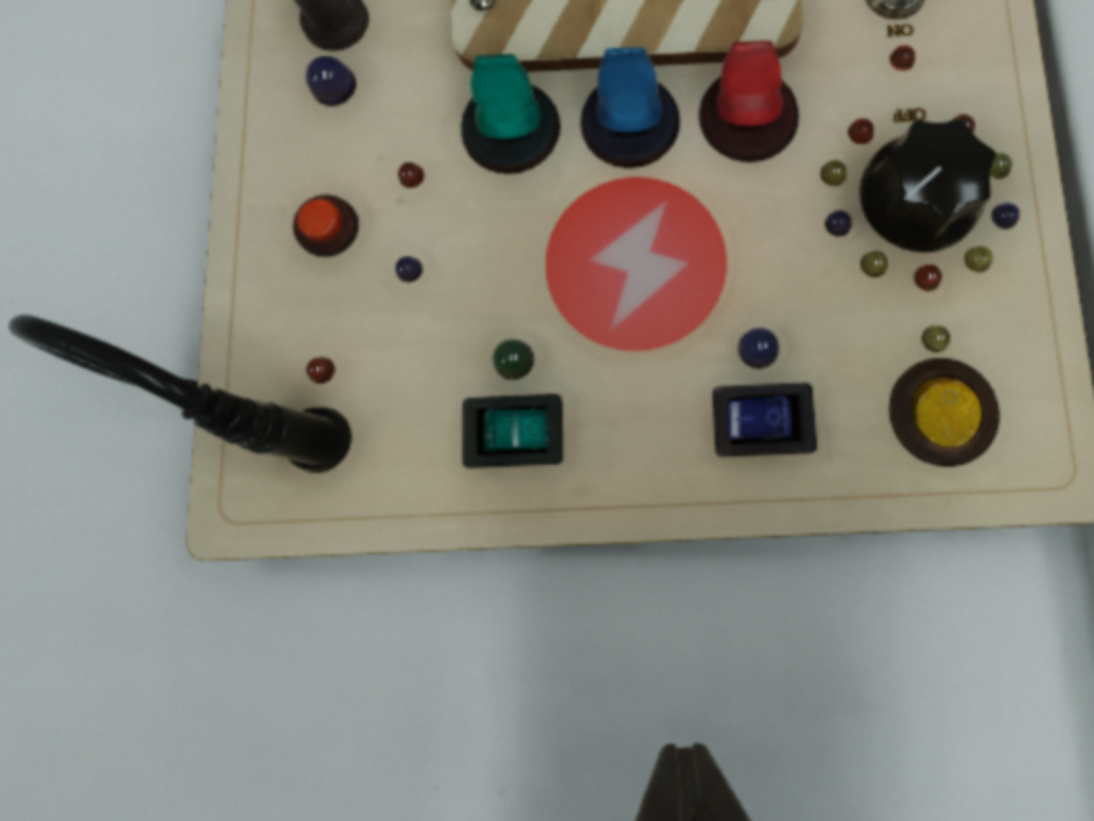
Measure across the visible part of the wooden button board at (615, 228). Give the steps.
Physical span ≈ 19.3 cm
Edges: (208, 246), (1066, 210)
Apparent span = √((1066 − 208)² + (246 − 210)²) = 859 px
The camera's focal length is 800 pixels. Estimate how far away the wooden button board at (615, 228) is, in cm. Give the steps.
Depth = focal length × physical span / apparent span = 800 × 19.3 / 859 = 18.0 cm
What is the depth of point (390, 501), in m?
0.169
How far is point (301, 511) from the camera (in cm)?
16.9
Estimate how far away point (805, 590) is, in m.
0.192
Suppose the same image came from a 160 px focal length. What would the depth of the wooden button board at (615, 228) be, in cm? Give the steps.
Depth = focal length × physical span / apparent span = 160 × 19.3 / 859 = 3.6 cm
